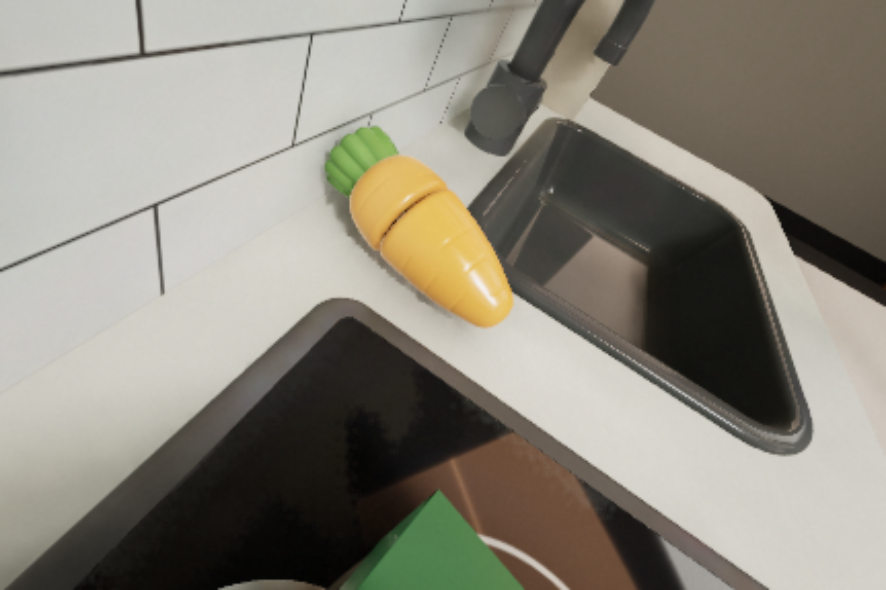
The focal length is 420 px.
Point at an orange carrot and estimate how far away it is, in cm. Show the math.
Pixel: (422, 247)
Edges: (425, 293), (484, 234)
Apparent size = sqrt((484 - 425)**2 + (293 - 234)**2) = 83 px
Physical size ~ 3.0 cm
Distance = focal length * physical size / apparent size = 420 * 3.0 / 83 = 15.2 cm
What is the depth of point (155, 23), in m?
0.078
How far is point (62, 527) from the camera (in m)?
0.083
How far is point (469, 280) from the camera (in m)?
0.140
